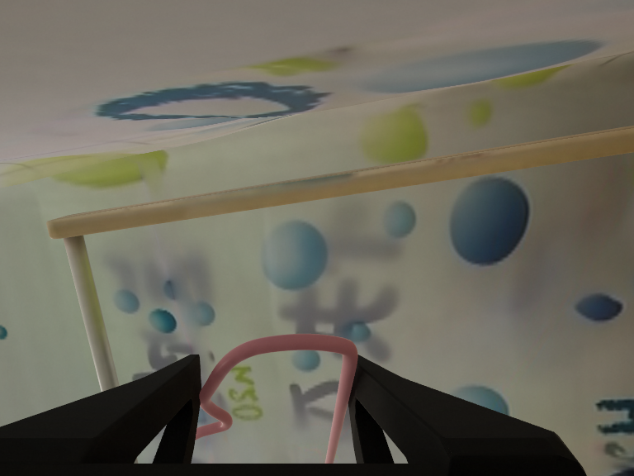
Can you tell if pixel (171, 459) is more than 5 centimeters away from the camera? Yep
Which is the more faraway one, the pink wire hanger at (314, 344) or pixel (59, 236)? pixel (59, 236)
Let me know the depth of pixel (210, 381). [cm] No need to be exact. Number only. 13
Tell me which of pixel (380, 457) and pixel (306, 191) is more distant from the lens. pixel (306, 191)
what is distance of pixel (533, 148) to the camera
[cm] No need to be exact. Number only. 29
